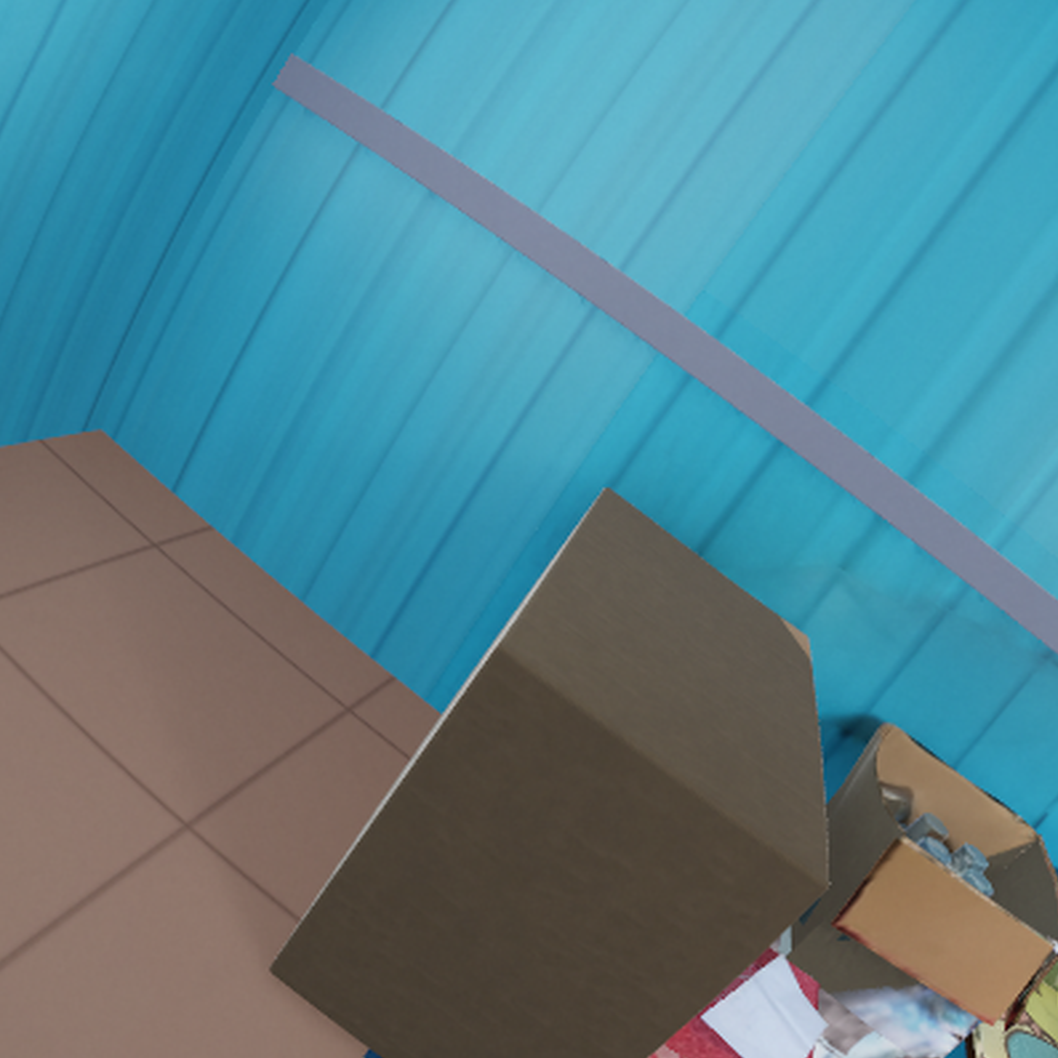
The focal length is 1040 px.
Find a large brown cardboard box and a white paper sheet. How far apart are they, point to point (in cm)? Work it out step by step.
Large brown cardboard box: at (608, 811), depth ≈ 83.0 cm
White paper sheet: at (792, 1027), depth ≈ 95.2 cm
Gap across the image ≈ 29.9 cm
Depth gap = 95.2 − 83.0 = 12.2 cm
Distance = √(gap across the image² + depth gap²) = √(29.9² + 12.2²) = 32.3 cm
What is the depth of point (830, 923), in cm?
111.4
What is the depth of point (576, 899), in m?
0.858
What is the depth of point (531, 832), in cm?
85.0
